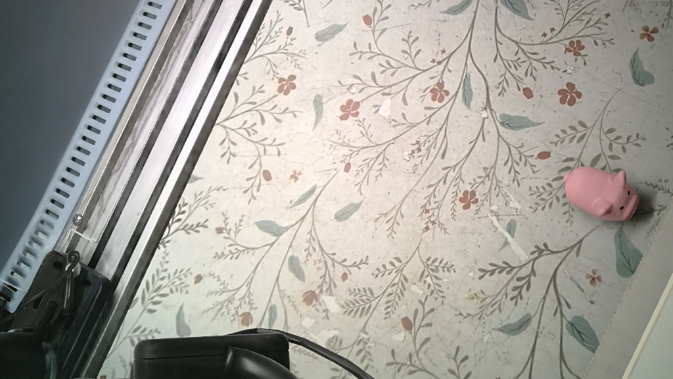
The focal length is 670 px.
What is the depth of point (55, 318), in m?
0.577
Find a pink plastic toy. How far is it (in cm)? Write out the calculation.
Location: (591, 195)
Endpoints: (565, 189), (638, 198)
Size in the image = sqrt((638 - 565)**2 + (198 - 189)**2) = 74 px
Actual size ~ 4.6 cm
Depth = focal length * actual size / size in the image = 670 * 4.6 / 74 = 41.6 cm
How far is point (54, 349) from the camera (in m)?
0.569
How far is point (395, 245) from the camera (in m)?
0.506
